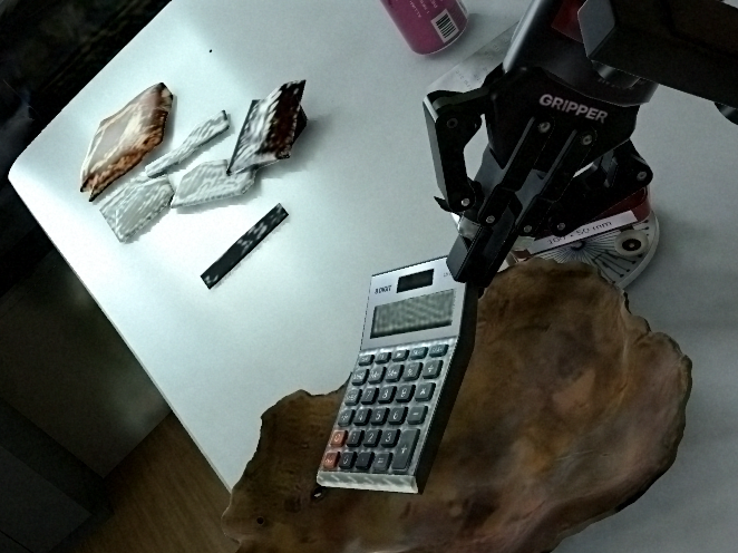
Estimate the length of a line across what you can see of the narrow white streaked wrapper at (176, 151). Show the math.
True span ≈ 12.3 cm
Edge pixels: (146, 173), (226, 116)
Span in pixels = √((226 − 146)² + (173 − 116)²) = 98 px
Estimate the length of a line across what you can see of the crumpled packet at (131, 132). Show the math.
True span ≈ 15.8 cm
Edge pixels: (80, 174), (172, 100)
Span in pixels = √((172 − 80)² + (174 − 100)²) = 118 px
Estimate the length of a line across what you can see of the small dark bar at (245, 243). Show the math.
True span ≈ 10.7 cm
Edge pixels: (204, 283), (283, 208)
Span in pixels = √((283 − 204)² + (283 − 208)²) = 109 px
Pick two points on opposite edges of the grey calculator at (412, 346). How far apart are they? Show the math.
True span ≈ 14.5 cm
Edge pixels: (373, 491), (438, 256)
Span in pixels = √((438 − 373)² + (491 − 256)²) = 244 px
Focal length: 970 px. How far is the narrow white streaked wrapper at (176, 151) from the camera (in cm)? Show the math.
Distance = focal length × true span / span in pixels = 970 × 12.3 / 98 = 121.7 cm
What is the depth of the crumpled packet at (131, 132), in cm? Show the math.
Distance = focal length × true span / span in pixels = 970 × 15.8 / 118 = 129.9 cm
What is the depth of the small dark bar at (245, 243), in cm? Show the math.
Distance = focal length × true span / span in pixels = 970 × 10.7 / 109 = 95.2 cm
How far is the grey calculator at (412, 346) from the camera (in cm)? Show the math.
Distance = focal length × true span / span in pixels = 970 × 14.5 / 244 = 57.6 cm
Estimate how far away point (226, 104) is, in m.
1.200
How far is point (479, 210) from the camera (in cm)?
52.0
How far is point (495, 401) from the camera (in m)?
0.636
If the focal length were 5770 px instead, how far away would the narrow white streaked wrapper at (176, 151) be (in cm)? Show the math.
Distance = focal length × true span / span in pixels = 5770 × 12.3 / 98 = 724.2 cm
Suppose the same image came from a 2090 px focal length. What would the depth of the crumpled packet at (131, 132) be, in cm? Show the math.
Distance = focal length × true span / span in pixels = 2090 × 15.8 / 118 = 279.8 cm
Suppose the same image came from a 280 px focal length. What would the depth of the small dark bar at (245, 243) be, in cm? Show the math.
Distance = focal length × true span / span in pixels = 280 × 10.7 / 109 = 27.5 cm
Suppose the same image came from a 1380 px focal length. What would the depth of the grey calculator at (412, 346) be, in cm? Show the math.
Distance = focal length × true span / span in pixels = 1380 × 14.5 / 244 = 82.0 cm
